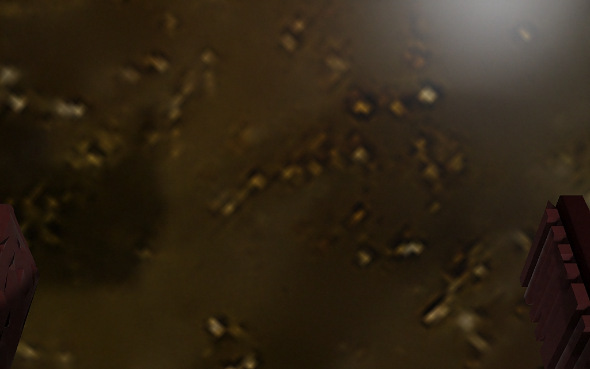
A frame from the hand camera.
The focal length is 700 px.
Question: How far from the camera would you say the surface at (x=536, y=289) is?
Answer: 12.8cm

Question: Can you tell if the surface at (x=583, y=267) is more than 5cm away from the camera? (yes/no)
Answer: yes

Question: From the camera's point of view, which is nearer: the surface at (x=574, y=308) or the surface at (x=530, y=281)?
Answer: the surface at (x=574, y=308)

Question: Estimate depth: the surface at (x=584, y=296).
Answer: 10.9cm

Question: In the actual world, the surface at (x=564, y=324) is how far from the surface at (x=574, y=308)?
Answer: 0.5cm

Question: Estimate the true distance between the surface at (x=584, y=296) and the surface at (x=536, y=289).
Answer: 1.9cm

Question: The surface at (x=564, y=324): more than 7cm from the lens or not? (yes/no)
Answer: yes

